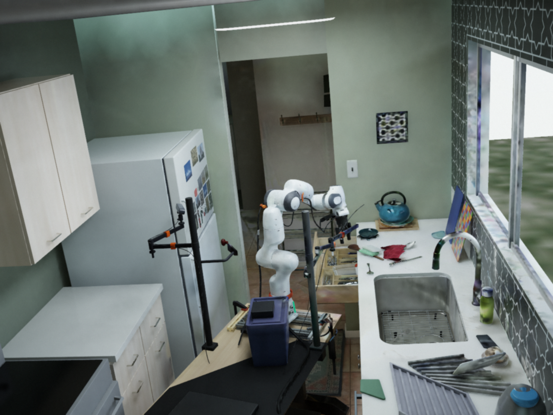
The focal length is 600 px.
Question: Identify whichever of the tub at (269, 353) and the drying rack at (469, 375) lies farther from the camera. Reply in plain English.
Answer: For the tub at (269, 353) versus the drying rack at (469, 375), the deeper object is the tub.

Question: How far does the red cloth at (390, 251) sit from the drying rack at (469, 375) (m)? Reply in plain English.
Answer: Measured point to point, the drying rack at (469, 375) and the red cloth at (390, 251) are 1.22 m apart.

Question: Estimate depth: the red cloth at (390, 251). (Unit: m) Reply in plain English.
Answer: From the viewpoint of this photo, the red cloth at (390, 251) is 3.55 m away.

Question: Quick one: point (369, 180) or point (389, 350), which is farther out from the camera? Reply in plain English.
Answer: Of point (389, 350) and point (369, 180), the camera is farther from point (369, 180).

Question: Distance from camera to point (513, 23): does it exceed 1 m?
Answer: yep

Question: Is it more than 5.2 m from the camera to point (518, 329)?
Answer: nope

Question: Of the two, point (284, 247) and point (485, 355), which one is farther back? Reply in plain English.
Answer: Seen from the camera, of point (284, 247) and point (485, 355) the further one is point (284, 247).

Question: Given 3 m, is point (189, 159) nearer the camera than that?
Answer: nope

